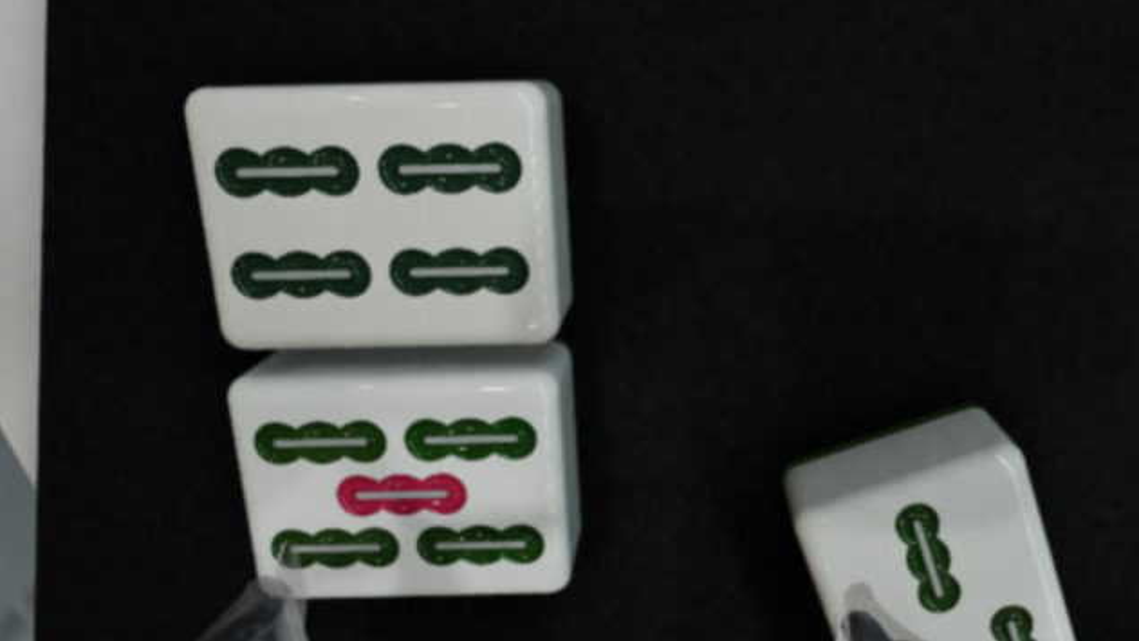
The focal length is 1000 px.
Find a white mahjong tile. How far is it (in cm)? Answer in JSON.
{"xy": [417, 257], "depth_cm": 12.6}
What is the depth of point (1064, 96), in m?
0.142
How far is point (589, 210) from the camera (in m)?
0.146
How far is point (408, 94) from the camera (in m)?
0.120
